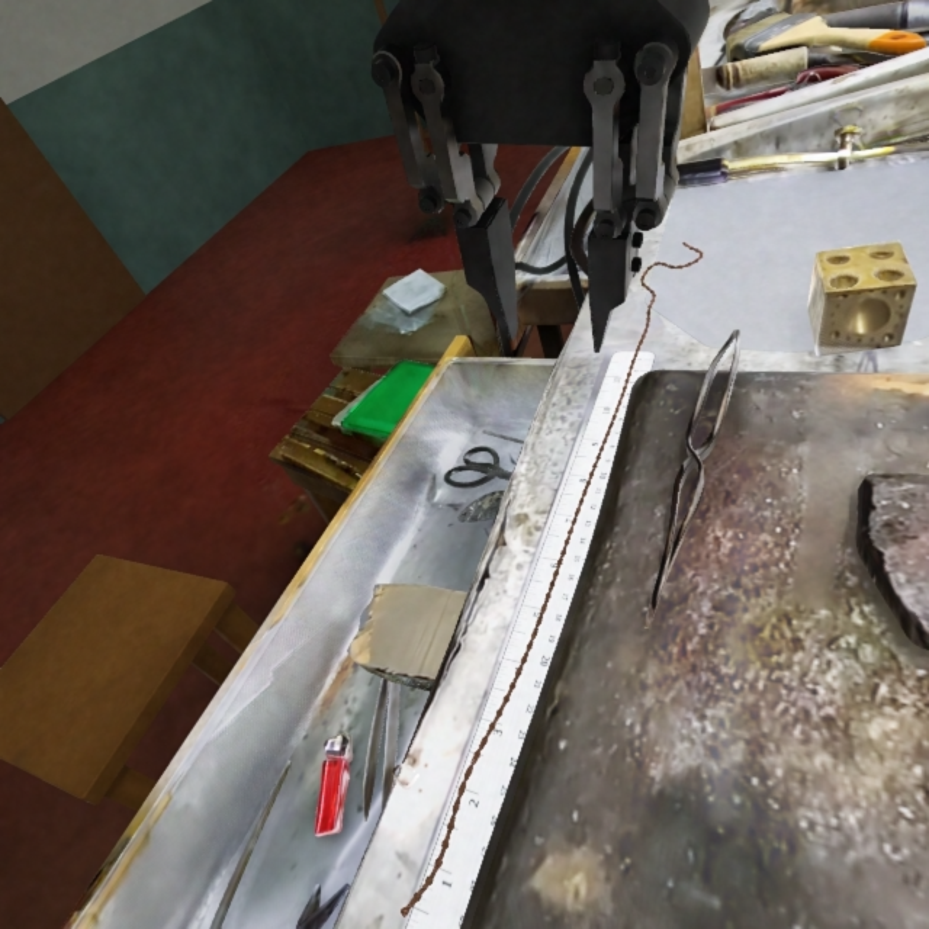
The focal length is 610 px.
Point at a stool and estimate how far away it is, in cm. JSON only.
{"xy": [79, 653], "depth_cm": 93.5}
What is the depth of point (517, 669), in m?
0.24
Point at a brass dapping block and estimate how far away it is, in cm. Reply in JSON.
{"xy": [873, 280], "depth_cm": 29.2}
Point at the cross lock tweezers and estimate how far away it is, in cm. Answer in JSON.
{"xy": [665, 566], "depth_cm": 22.4}
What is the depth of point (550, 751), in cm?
20.1
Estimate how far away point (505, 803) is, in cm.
19.4
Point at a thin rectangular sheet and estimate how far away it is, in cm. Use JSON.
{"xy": [900, 179], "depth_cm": 40.3}
